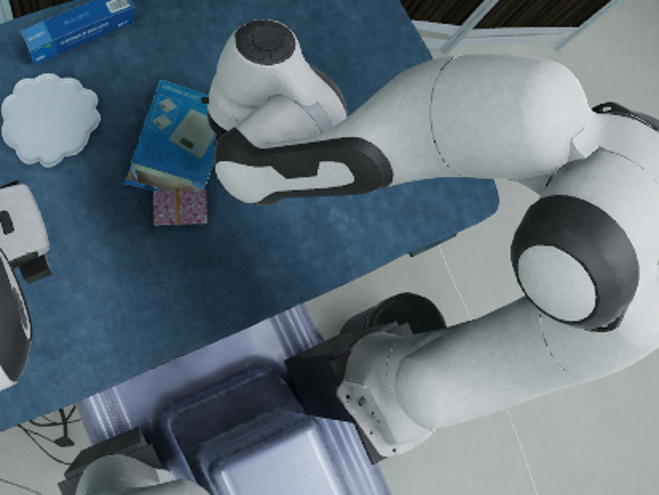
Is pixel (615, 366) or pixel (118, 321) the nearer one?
pixel (615, 366)
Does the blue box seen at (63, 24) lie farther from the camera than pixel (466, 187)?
no
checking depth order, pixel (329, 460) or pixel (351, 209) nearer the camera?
pixel (329, 460)
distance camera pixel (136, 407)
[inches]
roughly 47.2 in
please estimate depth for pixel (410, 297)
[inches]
roughly 62.0 in
